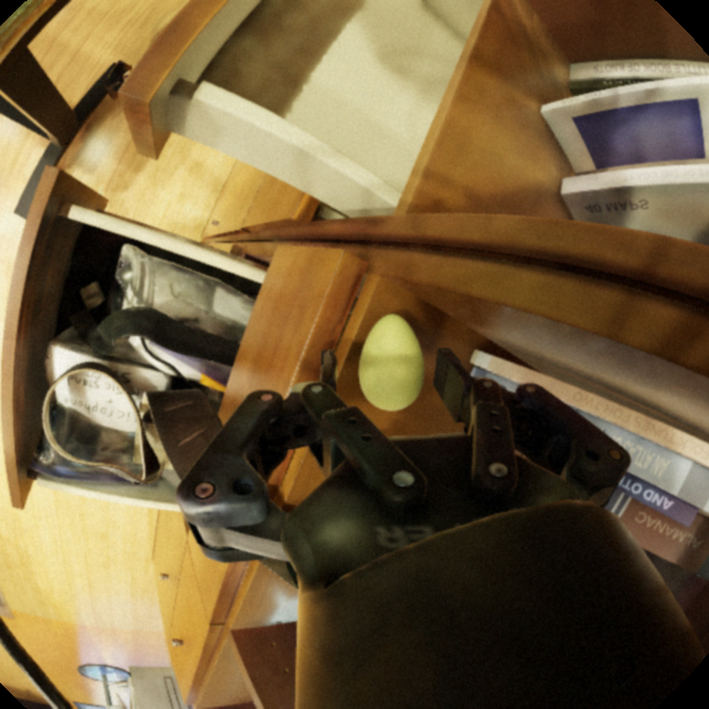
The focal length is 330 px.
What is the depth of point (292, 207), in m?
0.283
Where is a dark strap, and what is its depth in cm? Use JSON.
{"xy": [170, 339], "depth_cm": 25.8}
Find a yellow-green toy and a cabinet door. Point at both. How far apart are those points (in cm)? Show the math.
Yellow-green toy: at (380, 378), depth ≈ 16.4 cm
Cabinet door: at (217, 223), depth ≈ 74.1 cm
Gap across the image ≈ 47.9 cm
Depth gap = 74.1 - 16.4 = 57.7 cm
Distance = √(gap across the image² + depth gap²) = √(47.9² + 57.7²) = 75.0 cm
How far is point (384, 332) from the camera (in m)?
0.166
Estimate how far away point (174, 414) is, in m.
0.234
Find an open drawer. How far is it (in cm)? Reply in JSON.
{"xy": [41, 293], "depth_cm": 21.6}
